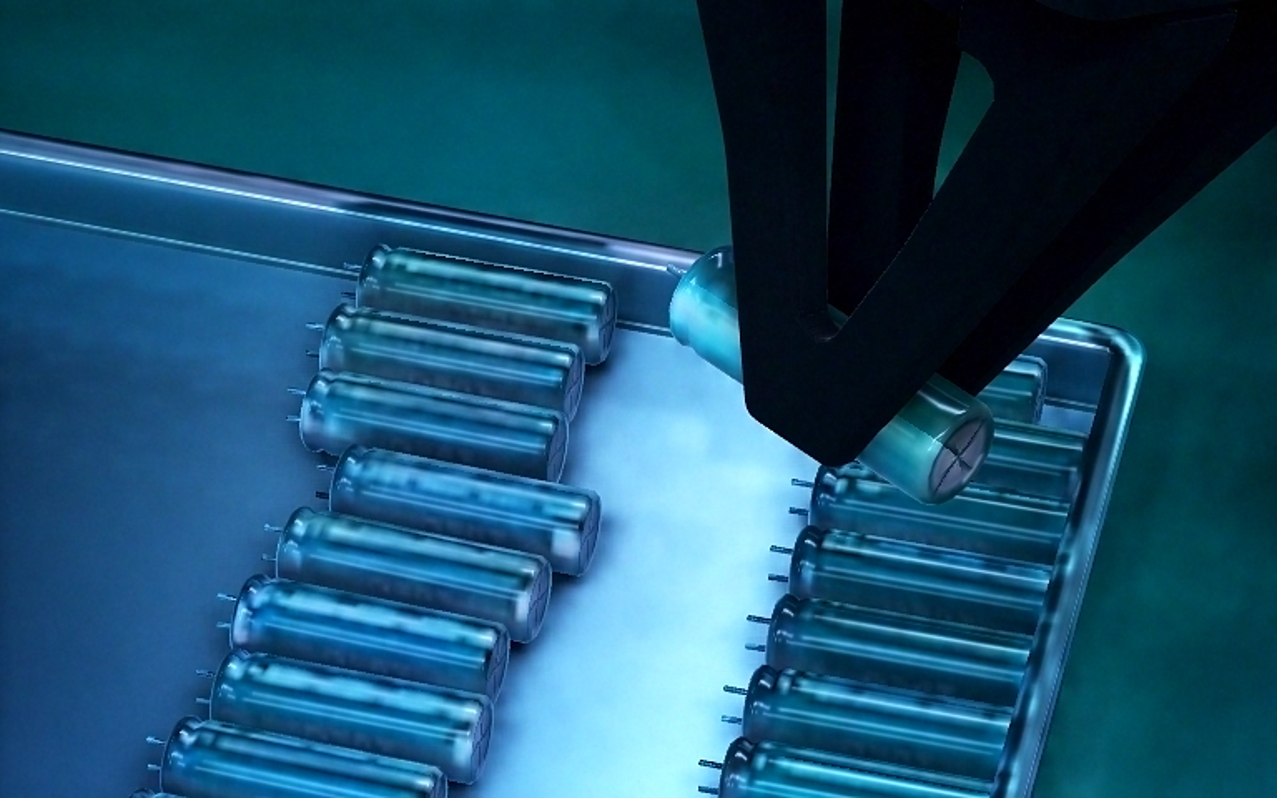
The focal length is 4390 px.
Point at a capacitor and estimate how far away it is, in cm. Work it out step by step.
Location: (960, 439)
Edge pixels: (900, 490), (966, 391)
Span in the image = √((966 - 900)² + (490 - 391)²) = 119 px
True span ≈ 1.4 cm
Depth = focal length × true span / span in the image = 4390 × 1.4 / 119 = 51.6 cm
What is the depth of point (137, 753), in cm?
66.1
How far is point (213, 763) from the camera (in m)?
0.64
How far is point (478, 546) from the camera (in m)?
0.67
